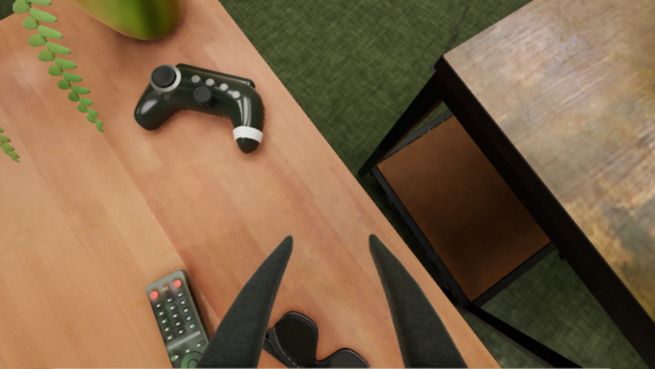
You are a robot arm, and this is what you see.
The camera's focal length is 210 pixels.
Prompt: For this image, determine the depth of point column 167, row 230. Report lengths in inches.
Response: 10.4

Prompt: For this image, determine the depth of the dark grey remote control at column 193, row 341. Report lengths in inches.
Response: 9.1

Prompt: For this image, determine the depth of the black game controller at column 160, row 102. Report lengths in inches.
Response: 10.3

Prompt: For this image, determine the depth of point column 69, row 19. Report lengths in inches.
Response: 12.0

